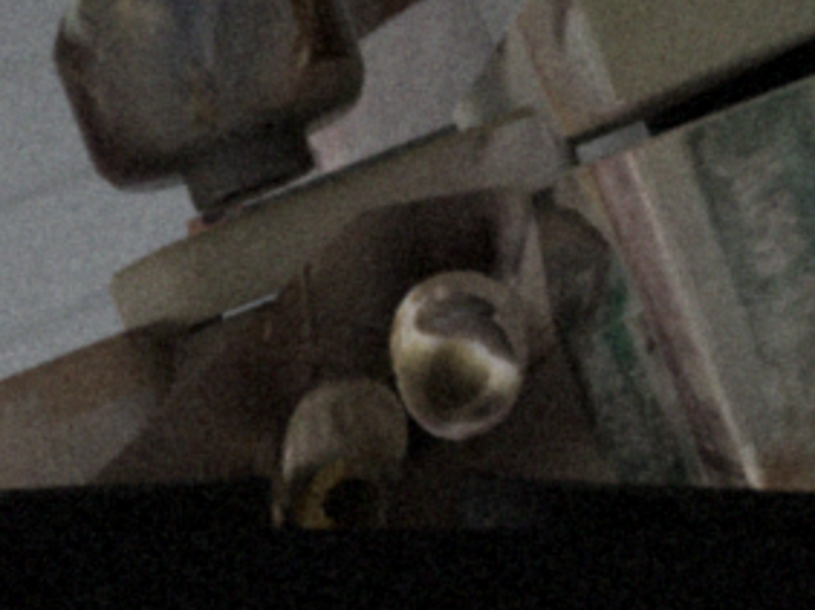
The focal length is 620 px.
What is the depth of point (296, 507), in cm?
10.9
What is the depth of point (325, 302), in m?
0.15
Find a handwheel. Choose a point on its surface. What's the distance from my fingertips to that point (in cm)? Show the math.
Where the fingertips would meet: pixel (365, 509), depth ≈ 12.0 cm
Handwheel: pixel (183, 88), depth ≈ 16.5 cm
Ahead = object depth − fingertip depth = 16.5 − 12.0 = 4.5 cm
Right of the fingertips ≈ -4.7 cm
Down from the fingertips ≈ -9.6 cm
Total distance = √(ahead² + right² + down²) = √(4.5² + (-4.7)² + (-9.6)²) = 11.6 cm
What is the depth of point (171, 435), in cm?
15.1
